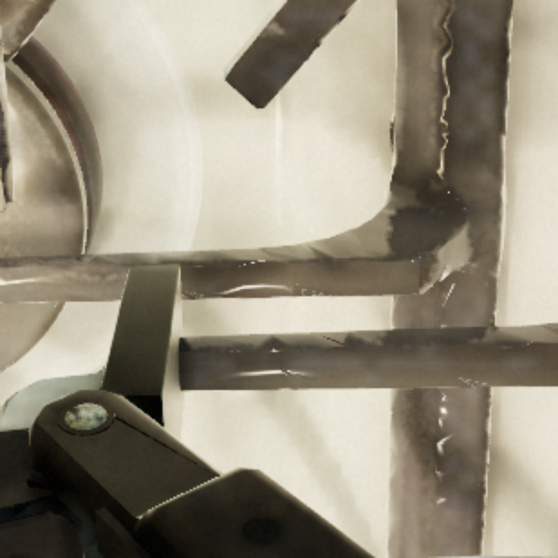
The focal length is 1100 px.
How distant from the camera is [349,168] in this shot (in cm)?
22.2

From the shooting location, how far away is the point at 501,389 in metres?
0.22

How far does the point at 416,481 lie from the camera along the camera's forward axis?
0.22 m

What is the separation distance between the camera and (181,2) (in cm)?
21.6

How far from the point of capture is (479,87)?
0.19 metres

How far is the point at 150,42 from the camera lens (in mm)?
219

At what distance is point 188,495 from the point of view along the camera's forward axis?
0.10m

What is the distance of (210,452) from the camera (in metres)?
0.26
